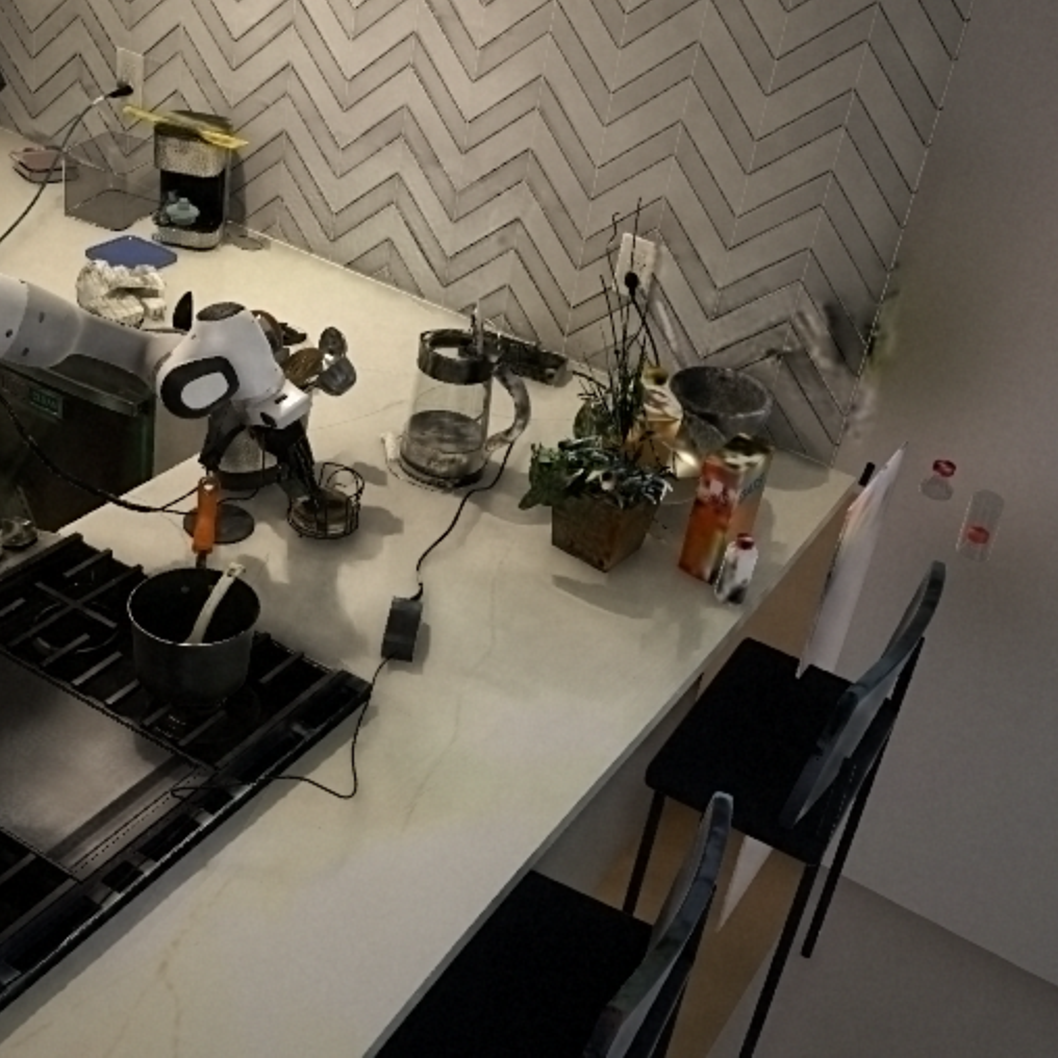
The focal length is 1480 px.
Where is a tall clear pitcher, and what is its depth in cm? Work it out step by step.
Pixel: (448, 361)
Endpoints: (418, 338), (485, 462)
Apparent size = sqrt((485 - 418)^2 + (462 - 338)^2) = 141 px
True size ≈ 24.3 cm
Depth = focal length * true size / apparent size = 1480 * 24.3 / 141 = 255.1 cm
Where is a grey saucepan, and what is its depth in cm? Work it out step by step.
Pixel: (159, 619)
Endpoints: (129, 600), (249, 585)
Apparent size = sqrt((249 - 129)^2 + (600 - 585)^2) = 121 px
True size ≈ 15.8 cm
Depth = focal length * true size / apparent size = 1480 * 15.8 / 121 = 193.3 cm
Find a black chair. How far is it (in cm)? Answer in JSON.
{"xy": [825, 763], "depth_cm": 222.2}
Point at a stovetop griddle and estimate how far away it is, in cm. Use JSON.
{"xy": [48, 775], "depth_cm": 180.7}
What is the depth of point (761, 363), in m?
2.841
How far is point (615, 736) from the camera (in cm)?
207.5
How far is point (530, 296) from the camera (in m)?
3.056
